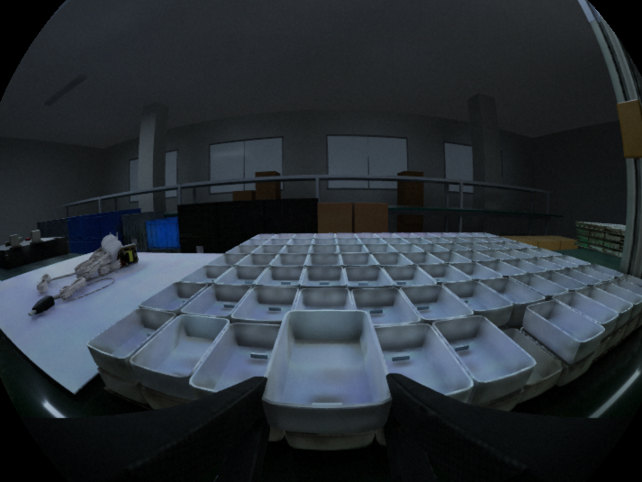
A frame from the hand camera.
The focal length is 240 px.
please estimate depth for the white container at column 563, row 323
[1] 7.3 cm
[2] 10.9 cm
2

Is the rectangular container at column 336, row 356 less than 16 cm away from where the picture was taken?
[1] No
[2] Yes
2

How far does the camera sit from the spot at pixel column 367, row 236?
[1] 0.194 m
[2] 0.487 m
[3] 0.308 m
2

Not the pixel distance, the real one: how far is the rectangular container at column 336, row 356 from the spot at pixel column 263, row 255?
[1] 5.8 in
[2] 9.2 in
2

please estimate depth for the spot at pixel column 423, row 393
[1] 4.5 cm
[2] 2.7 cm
1

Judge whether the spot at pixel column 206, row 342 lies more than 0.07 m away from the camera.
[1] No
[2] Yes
2

